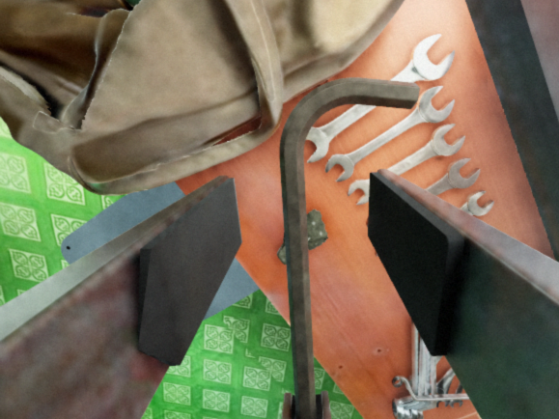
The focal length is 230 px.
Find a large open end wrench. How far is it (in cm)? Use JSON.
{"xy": [408, 74], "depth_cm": 22.7}
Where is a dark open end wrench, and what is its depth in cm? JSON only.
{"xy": [440, 185], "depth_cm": 26.0}
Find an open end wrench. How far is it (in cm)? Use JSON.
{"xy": [433, 151], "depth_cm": 25.0}
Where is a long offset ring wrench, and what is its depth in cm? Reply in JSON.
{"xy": [414, 352], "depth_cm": 31.4}
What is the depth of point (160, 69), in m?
0.14
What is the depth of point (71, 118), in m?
0.14
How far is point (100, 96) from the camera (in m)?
0.13
